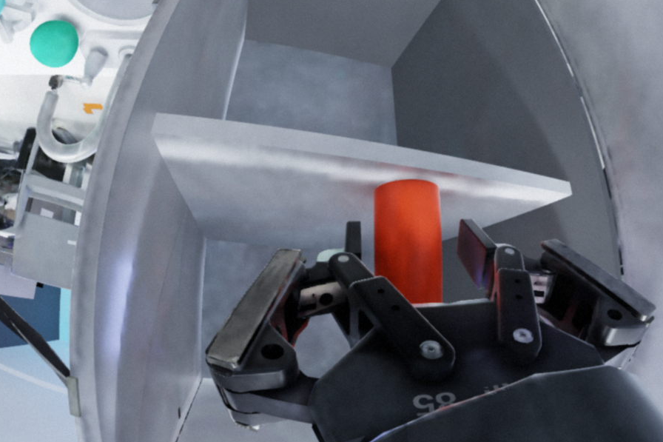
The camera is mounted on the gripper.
Euclidean distance to the green ball-like toy located at x=57, y=42 from fingertips (mm):
404
horizontal and vertical end effector correction for the faucet handle located at x=96, y=54 (mm):
336 to the left and 143 up
depth to the faucet handle located at x=96, y=54 (mm):
282
